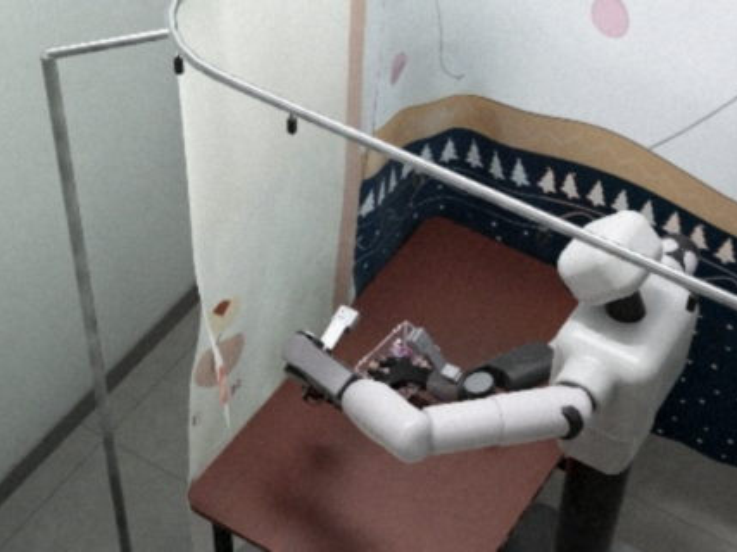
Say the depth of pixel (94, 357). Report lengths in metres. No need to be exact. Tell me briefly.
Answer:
2.8 meters, roughly.
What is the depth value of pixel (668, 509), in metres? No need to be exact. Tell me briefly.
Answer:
Maybe 4.2 meters.
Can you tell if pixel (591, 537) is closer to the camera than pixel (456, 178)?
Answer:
No
